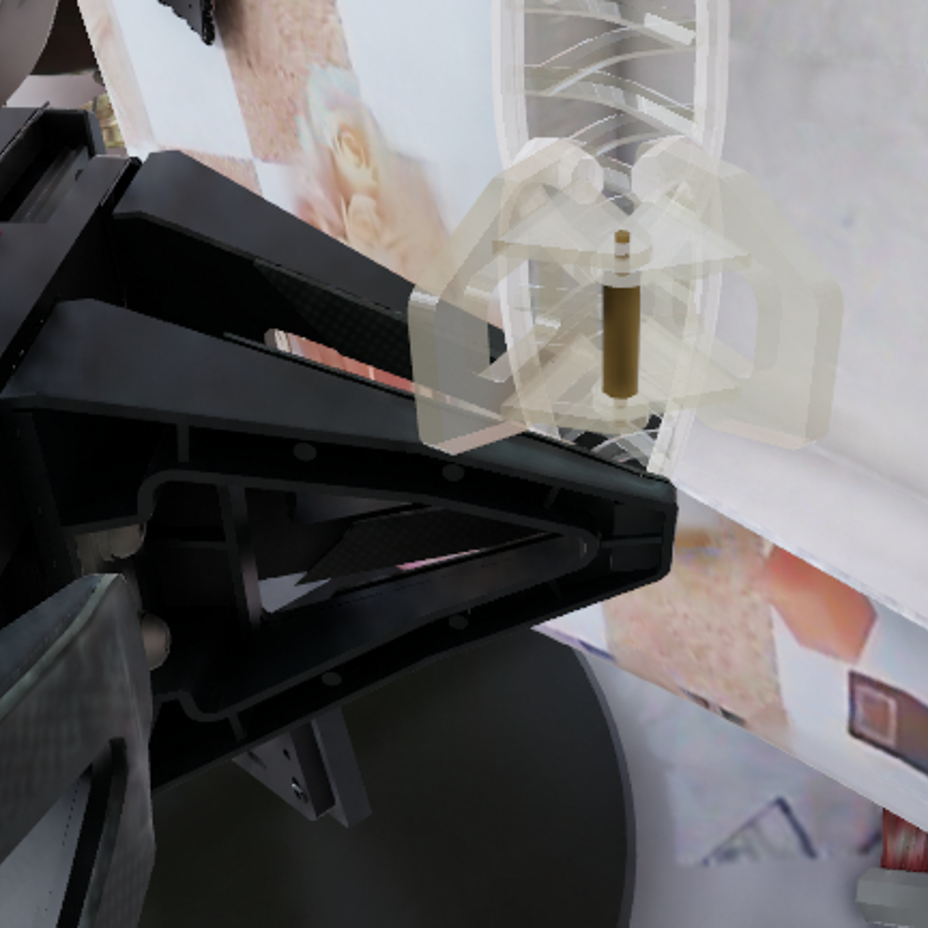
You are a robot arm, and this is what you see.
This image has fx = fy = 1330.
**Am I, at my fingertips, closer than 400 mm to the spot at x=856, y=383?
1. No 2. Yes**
2

